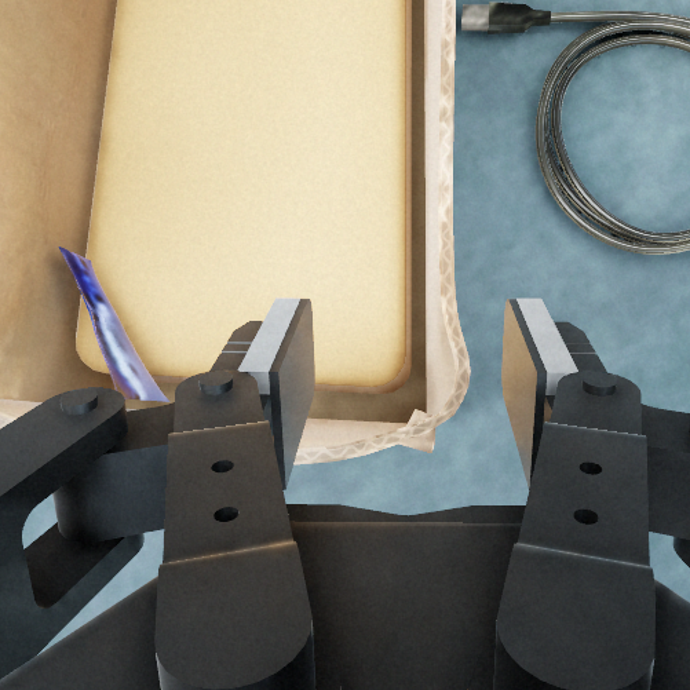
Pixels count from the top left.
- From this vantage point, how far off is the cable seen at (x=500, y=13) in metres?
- 0.343 m
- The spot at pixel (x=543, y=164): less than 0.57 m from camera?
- yes
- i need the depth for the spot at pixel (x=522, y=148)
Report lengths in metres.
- 0.344 m
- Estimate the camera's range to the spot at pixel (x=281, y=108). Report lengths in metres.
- 0.290 m
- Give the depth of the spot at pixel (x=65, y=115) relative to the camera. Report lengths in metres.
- 0.278 m
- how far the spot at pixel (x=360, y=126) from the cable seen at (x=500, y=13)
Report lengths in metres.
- 0.113 m
